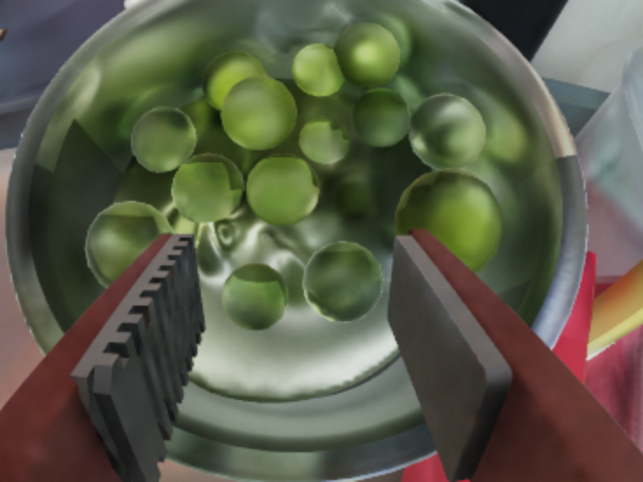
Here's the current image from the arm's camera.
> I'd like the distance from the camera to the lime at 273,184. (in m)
0.120 m
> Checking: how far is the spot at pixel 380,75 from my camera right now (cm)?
13.2 cm
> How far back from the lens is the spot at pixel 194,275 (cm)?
6.9 cm
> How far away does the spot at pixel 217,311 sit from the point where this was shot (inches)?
4.7 in
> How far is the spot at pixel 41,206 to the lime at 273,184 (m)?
0.069 m
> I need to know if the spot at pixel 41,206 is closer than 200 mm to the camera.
yep
